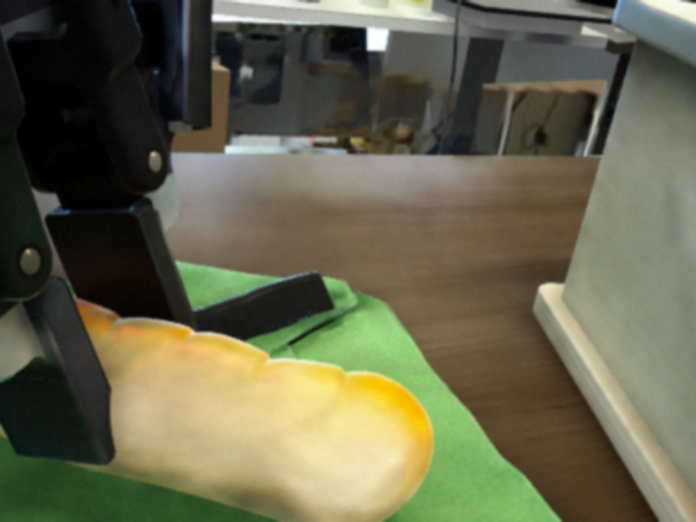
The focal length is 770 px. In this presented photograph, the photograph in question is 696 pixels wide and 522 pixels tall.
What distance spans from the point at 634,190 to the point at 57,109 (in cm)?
15.5

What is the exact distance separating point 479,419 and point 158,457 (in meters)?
0.101

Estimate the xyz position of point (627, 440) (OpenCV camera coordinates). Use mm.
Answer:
(75, 48, 202)

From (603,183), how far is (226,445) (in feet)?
0.505

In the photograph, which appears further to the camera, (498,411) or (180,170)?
(180,170)

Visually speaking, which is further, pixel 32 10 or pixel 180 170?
pixel 180 170

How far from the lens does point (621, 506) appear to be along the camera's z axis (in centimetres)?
18.9

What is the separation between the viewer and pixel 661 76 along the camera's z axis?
0.686 ft

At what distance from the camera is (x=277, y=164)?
373 millimetres

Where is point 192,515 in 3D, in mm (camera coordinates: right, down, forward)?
(-33, 54, 165)

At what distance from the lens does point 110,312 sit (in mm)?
160

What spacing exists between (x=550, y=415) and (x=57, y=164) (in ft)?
0.484

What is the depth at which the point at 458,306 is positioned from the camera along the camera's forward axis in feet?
0.888

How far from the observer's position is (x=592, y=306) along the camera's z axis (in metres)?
0.241

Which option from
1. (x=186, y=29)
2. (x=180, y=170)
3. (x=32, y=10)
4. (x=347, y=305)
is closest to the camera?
(x=32, y=10)

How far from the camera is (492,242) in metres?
0.325

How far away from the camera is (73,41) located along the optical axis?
0.130 meters
